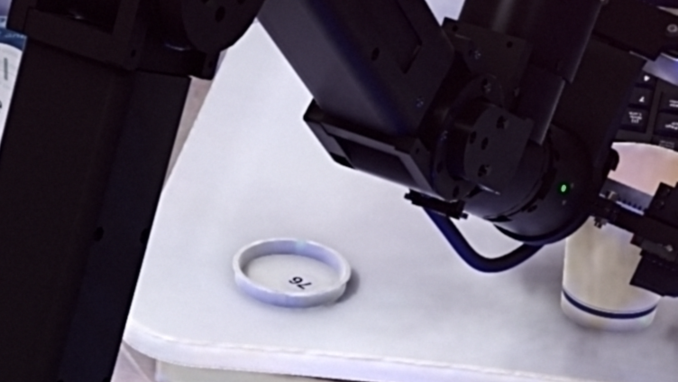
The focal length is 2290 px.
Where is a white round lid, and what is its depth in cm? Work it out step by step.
Pixel: (310, 285)
Endpoints: (233, 268), (349, 278)
Apparent size = √((349 - 233)² + (278 - 268)²) = 116 px
Physical size ≈ 6.6 cm
Depth = focal length · physical size / apparent size = 2290 · 6.6 / 116 = 130.3 cm
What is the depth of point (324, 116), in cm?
103.7
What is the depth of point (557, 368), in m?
1.241
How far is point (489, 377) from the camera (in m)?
1.238
